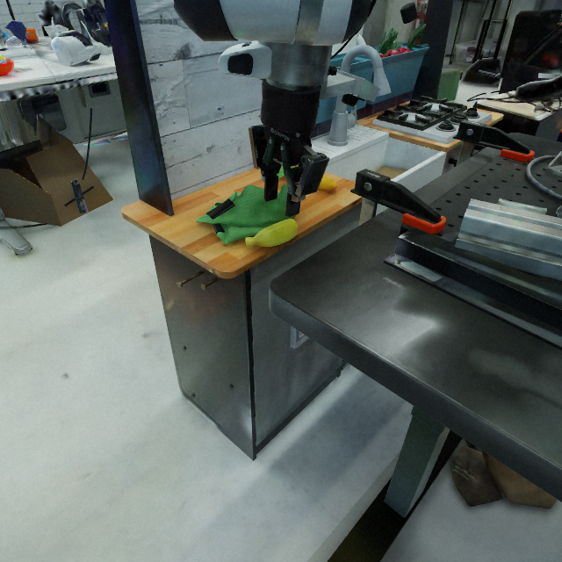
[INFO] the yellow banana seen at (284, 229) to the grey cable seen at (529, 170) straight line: 33.7cm
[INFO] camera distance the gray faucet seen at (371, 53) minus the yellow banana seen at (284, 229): 23.6cm
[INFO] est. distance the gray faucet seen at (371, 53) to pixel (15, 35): 166.0cm
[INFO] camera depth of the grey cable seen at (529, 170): 53.9cm
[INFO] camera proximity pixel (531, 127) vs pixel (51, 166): Pixel (531, 127)
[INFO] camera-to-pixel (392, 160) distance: 115.0cm
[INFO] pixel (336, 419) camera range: 108.5cm
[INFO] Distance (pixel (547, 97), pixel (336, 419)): 138.3cm
